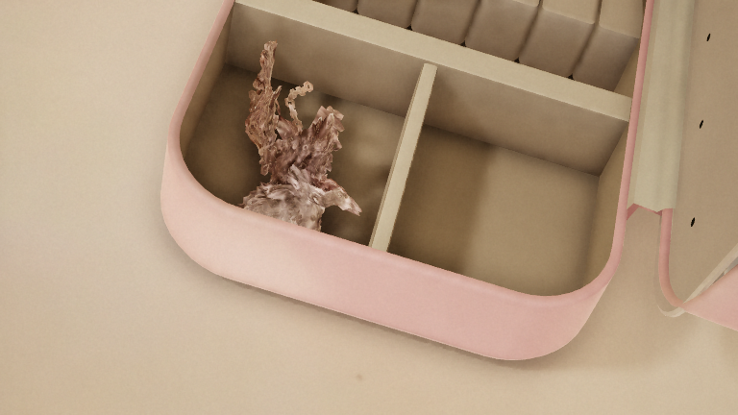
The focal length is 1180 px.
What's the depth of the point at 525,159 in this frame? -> 12.4 in
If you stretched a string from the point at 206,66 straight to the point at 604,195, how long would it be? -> 4.2 in
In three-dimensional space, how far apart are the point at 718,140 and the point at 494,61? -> 2.6 in
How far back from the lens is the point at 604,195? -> 11.9 in
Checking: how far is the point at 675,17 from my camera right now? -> 12.2 in
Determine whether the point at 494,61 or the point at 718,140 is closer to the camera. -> The point at 718,140
